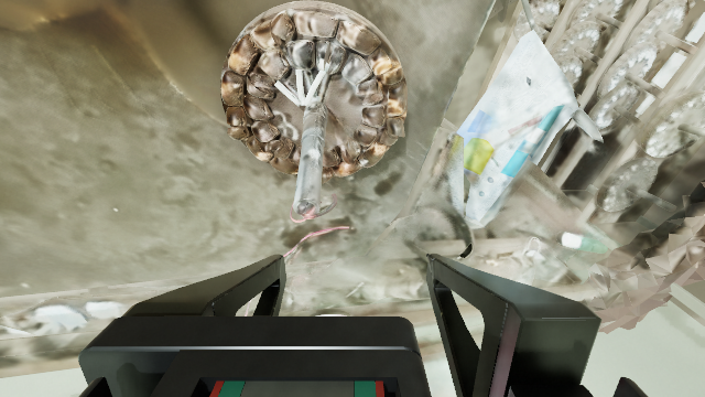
(1) How far off is the stator near column 345, row 104 from the spot at column 544, row 382? Give it in centimetres.
Solution: 20.6 centimetres.
(2) How much is the distance from the spot at column 603, row 243 to the spot at column 660, row 143? Give it in centimetres.
Solution: 23.2 centimetres.
(3) From the camera, how far is the spot at column 557, row 120? Give it in centimetres.
Solution: 66.5 centimetres.
(4) Which is closest to the camera between the stator near column 345, row 104 and the spot at column 590, row 206?
Solution: The stator near column 345, row 104.
